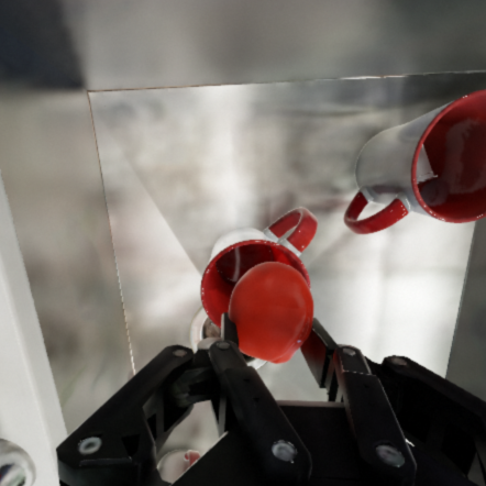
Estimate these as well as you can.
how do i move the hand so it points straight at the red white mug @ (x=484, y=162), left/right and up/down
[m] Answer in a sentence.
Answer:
The offset is 0.192 metres right and 0.103 metres up.
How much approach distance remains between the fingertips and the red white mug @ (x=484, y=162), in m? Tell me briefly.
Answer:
Estimated 0.097 metres.
